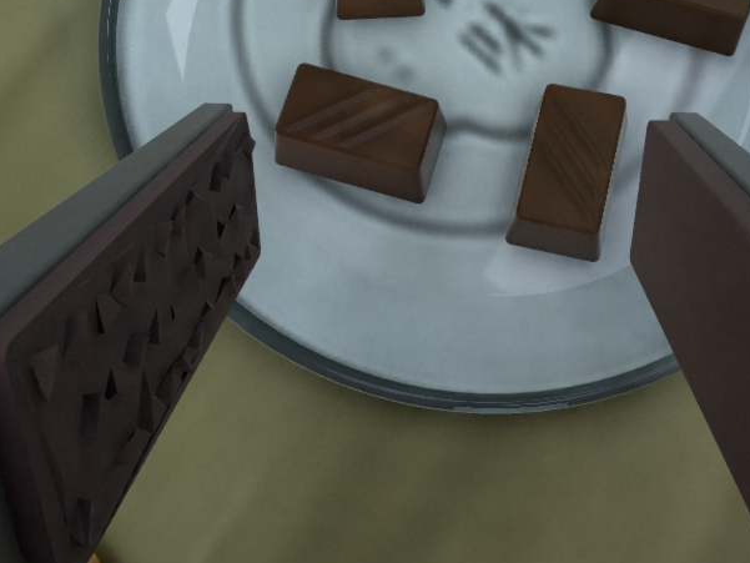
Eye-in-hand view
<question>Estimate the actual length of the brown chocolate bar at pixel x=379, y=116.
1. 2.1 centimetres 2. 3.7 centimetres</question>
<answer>2</answer>
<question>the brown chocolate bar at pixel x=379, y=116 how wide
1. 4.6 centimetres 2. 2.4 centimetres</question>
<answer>2</answer>
